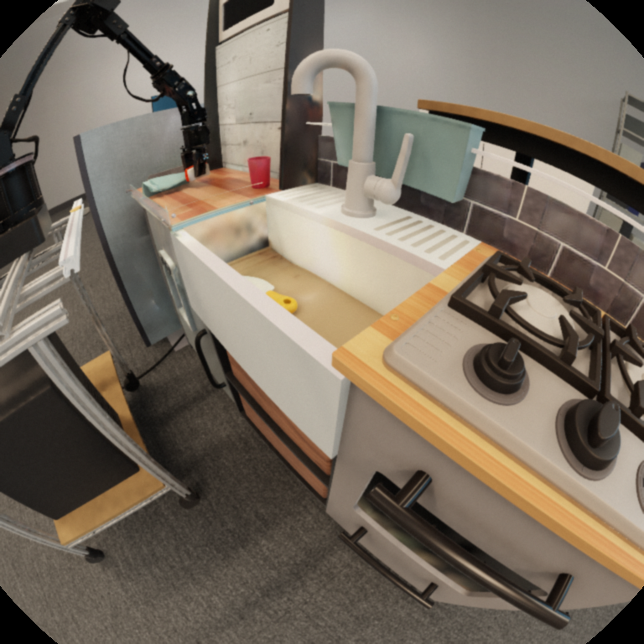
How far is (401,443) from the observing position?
177mm

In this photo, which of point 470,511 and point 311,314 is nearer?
point 470,511

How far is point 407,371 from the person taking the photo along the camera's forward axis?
0.526 ft

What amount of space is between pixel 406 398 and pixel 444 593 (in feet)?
1.40

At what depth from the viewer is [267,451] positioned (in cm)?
63.7

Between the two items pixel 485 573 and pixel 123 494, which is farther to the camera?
pixel 123 494

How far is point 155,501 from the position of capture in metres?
0.51

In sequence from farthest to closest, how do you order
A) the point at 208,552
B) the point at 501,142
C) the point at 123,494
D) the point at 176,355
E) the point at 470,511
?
the point at 176,355
the point at 208,552
the point at 501,142
the point at 123,494
the point at 470,511

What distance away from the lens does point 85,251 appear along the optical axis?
1498 millimetres

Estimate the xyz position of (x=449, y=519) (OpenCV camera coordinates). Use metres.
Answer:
(0.101, 0.157, 0.175)

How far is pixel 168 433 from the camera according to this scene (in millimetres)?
649

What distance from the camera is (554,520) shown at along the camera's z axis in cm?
9.0

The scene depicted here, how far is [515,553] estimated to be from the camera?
12.8cm

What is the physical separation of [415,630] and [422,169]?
801 mm

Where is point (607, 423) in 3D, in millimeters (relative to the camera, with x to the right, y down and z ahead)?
(157, 56, 94)

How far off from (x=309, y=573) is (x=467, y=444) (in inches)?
21.19

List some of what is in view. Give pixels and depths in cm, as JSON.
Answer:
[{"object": "pinkish red cup", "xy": [262, 164], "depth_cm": 43.4}, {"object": "tap spout", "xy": [352, 63], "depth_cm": 23.3}, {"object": "tap lever", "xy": [389, 186], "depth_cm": 30.7}, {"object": "mint green folded cloth", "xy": [152, 185], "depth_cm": 45.8}, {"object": "knob", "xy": [507, 372], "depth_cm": 13.5}]

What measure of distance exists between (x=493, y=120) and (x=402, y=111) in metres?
0.28
